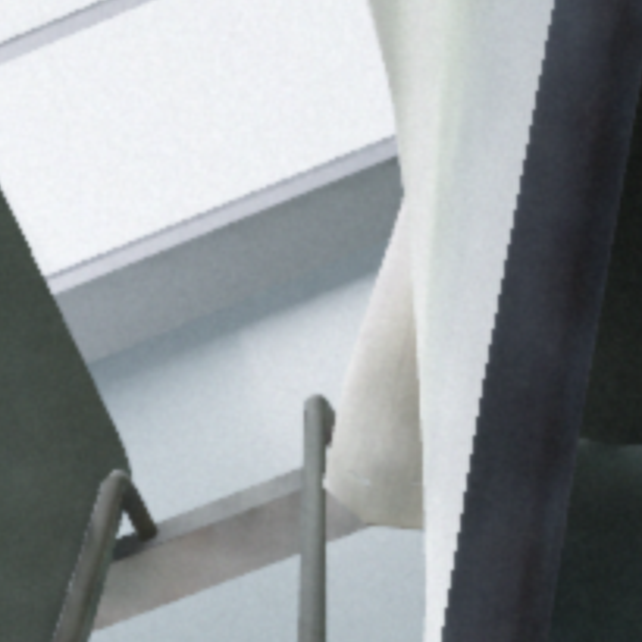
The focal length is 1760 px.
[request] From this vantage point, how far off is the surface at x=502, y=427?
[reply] Estimated at 0.12 m.
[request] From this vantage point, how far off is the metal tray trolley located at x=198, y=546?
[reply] Estimated at 0.78 m.
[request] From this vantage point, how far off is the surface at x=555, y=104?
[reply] Estimated at 0.12 m.
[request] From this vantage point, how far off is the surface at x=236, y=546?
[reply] Estimated at 0.78 m.
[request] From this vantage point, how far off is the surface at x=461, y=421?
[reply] Estimated at 0.13 m.
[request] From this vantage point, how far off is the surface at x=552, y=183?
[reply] Estimated at 0.12 m.
